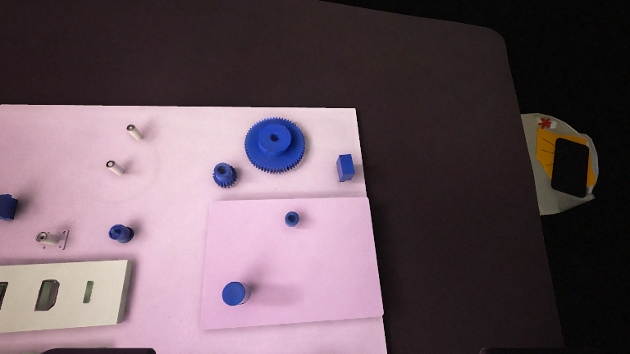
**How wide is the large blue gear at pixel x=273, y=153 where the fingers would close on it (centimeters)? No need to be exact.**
6 cm.

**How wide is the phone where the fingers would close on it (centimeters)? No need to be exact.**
9 cm.

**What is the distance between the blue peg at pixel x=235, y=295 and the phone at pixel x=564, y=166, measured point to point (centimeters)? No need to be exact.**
82 cm.

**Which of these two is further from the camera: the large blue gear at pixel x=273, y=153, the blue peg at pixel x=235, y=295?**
The large blue gear.

